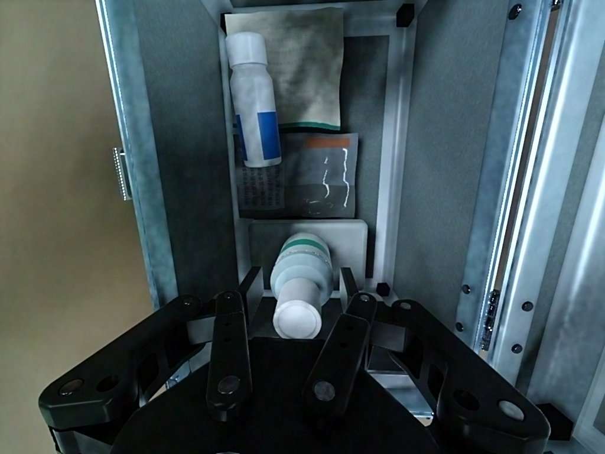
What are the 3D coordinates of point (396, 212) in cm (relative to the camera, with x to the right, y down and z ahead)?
(8.5, -1.3, 20.5)

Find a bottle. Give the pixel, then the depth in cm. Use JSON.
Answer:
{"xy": [251, 61], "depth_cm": 14.3}

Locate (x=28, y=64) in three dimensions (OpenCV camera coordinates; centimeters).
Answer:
(-24.6, -14.6, 20.5)

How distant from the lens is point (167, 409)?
0.063 m

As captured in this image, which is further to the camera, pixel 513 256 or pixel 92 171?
pixel 92 171

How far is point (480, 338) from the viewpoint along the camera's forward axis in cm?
10.6

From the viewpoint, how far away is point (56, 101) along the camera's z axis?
0.692ft

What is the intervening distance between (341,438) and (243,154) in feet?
0.540

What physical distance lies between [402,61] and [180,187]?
0.192 metres

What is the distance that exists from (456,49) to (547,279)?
0.392 feet

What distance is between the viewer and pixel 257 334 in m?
0.174

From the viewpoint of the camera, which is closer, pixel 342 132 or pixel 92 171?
pixel 342 132

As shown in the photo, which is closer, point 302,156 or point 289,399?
point 289,399

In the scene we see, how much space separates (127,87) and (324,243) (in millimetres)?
149

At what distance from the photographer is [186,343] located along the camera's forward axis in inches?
4.38

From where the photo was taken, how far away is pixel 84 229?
0.240 metres

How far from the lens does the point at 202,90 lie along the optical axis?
0.501 ft

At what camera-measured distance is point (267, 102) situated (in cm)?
15.5
